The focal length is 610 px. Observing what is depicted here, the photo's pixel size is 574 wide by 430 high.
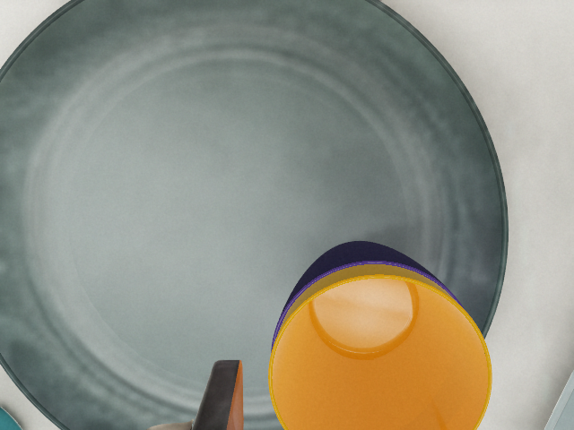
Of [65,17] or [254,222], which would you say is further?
[254,222]

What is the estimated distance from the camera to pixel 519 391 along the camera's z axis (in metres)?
0.327

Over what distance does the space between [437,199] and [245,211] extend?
0.095m

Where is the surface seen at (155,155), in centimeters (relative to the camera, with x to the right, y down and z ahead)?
(-6.4, -2.9, 29.8)

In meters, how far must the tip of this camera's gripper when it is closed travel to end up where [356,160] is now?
0.147

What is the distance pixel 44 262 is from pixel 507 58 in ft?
0.821

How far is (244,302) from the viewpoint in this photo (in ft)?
1.030

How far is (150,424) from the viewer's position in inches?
12.62

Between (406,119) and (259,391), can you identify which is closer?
(406,119)

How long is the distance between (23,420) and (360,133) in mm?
243

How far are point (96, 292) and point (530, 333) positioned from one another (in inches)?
8.96

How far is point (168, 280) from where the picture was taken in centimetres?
31.3

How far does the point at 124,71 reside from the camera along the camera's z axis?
0.950 feet

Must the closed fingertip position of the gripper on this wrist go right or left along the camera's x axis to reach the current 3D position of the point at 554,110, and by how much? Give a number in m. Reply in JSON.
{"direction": "right", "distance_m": 0.098}

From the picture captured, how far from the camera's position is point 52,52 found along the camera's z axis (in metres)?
0.271

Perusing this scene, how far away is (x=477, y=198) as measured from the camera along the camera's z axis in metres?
0.283

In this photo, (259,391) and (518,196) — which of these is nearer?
(518,196)

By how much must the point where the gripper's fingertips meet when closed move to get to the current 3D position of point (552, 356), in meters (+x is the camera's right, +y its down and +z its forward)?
(0.109, 0.032, 0.156)

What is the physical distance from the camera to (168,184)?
0.301 m

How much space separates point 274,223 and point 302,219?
0.014 metres

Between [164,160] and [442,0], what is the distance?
15.3 cm

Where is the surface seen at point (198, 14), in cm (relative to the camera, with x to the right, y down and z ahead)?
(-4.1, -9.2, 28.0)

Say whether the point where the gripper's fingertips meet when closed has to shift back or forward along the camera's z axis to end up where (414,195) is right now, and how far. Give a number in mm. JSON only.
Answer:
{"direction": "forward", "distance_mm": 133}

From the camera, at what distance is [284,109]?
0.958 ft

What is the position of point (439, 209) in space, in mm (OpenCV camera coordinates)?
(75, -3, 299)

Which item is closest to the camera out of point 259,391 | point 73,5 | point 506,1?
point 73,5

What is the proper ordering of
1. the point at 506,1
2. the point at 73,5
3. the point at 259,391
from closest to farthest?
the point at 73,5 < the point at 506,1 < the point at 259,391
